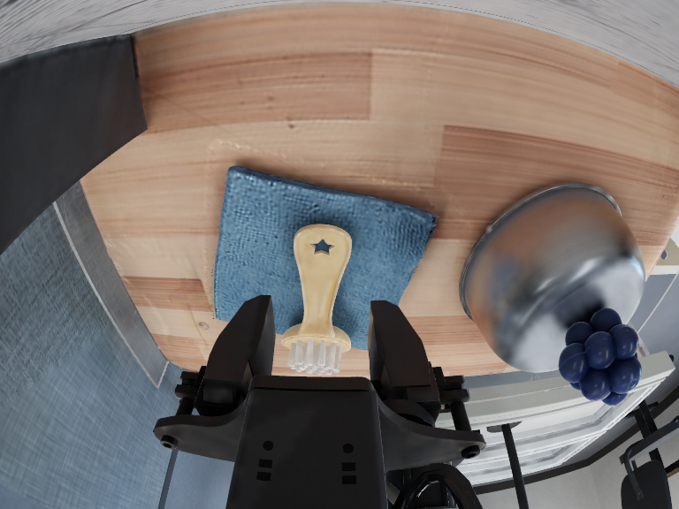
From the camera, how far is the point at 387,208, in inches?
5.8 inches
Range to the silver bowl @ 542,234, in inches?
5.2 inches
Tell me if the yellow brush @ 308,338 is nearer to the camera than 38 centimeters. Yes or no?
yes
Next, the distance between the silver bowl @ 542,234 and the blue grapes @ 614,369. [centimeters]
7.1 centimeters
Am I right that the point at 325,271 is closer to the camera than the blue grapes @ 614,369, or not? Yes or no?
no
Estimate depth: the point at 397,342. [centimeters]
10.8 centimeters
